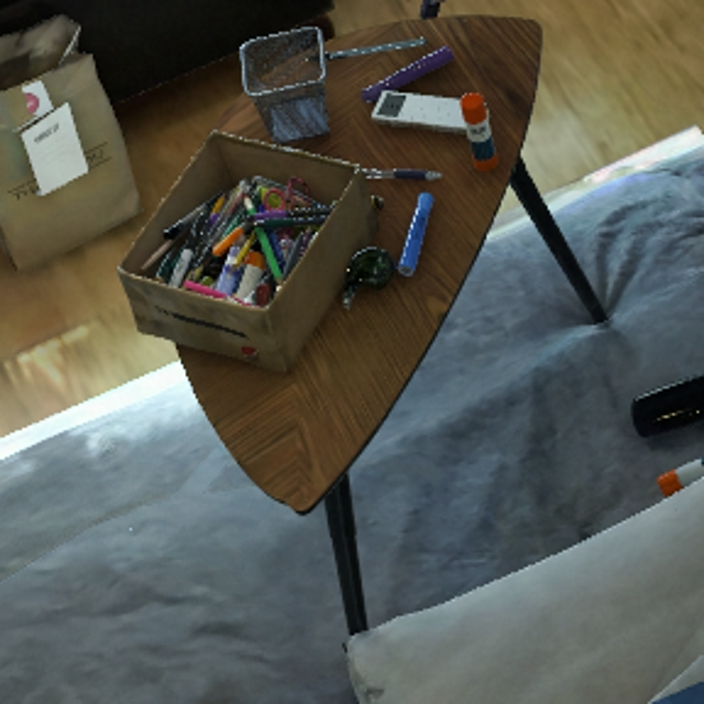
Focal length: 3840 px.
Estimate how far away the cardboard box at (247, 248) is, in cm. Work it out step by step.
Real size ≈ 26.3 cm
Edges: (186, 344), (309, 154)
Apparent size = √((309 − 186)² + (344 − 154)²) = 226 px
Depth = focal length × real size ÷ apparent size = 3840 × 26.3 ÷ 226 = 446.9 cm
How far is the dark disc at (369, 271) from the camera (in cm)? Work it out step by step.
Real size ≈ 6.2 cm
Edges: (344, 284), (393, 259)
Apparent size = √((393 − 344)² + (284 − 259)²) = 55 px
Depth = focal length × real size ÷ apparent size = 3840 × 6.2 ÷ 55 = 432.9 cm
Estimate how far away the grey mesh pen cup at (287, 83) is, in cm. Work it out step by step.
Real size ≈ 13.0 cm
Edges: (277, 34), (299, 141)
Apparent size = √((299 − 277)² + (141 − 34)²) = 109 px
Depth = focal length × real size ÷ apparent size = 3840 × 13.0 ÷ 109 = 458.0 cm
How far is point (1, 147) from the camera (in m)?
5.672
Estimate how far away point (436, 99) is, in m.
4.539
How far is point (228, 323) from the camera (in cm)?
430.9
